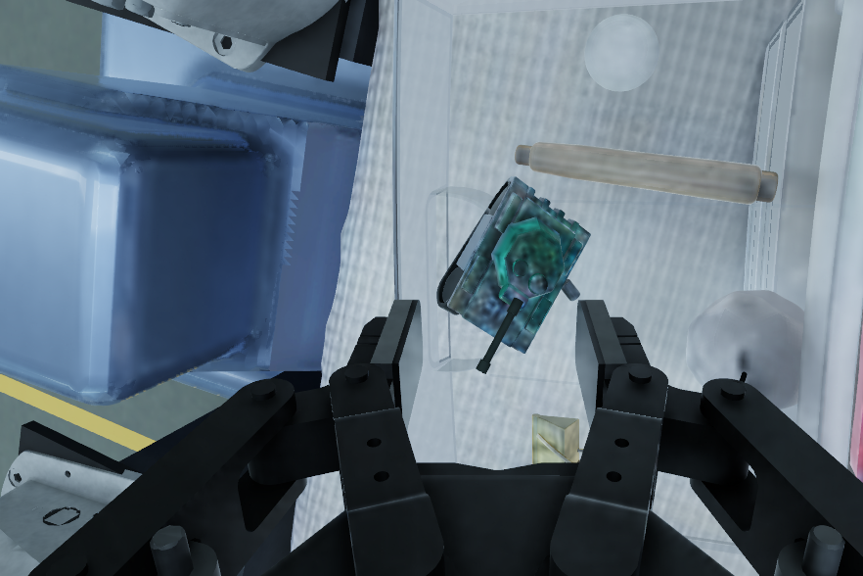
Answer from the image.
**Question:** How far forward must the end effector still travel before its fingertips draw level with the wooden stick? Roughly is fine. Reply in plain English.
**Answer:** The wooden stick lies ahead of the gripper tips, along the gripper axis, by 5 cm.

**Question:** How far would the fingers have to move in a straight line to touch the white ball? Roughly is fine. Reply in plain English.
**Answer:** The gap from the gripper tips to the white ball is around 10 cm.

**Question:** Tell me the up/down offset of the wooden stick relative to the end effector's line of sight in the wrist image. Roughly is fine. Reply in plain English.
**Answer:** In the wrist camera image, the vertical offset of the wooden stick from the gripper's pointing line is 3 cm up.

**Question:** Which way should the end effector shift to line up with the wooden stick, left or right? Reply in plain English.
**Answer:** In this image, the wooden stick sits on the gripper's right.

**Question:** In the wrist camera, up or down from the end effector centerline, how far is the point at 40,345? Roughly is fine. Reply in plain English.
**Answer:** To line the gripper up with the point at 40,345 in its own frame, it must move 15 cm down.

**Question:** Is the point at 40,254 further left than the gripper is?
**Answer:** Yes

**Question:** Given the gripper's current pointing direction, how far ahead of the fingertips is the point at 40,254? Roughly is fine. Reply in plain English.
**Answer:** The fingertips would draw level with the point at 40,254 after a forward move of 27 cm.

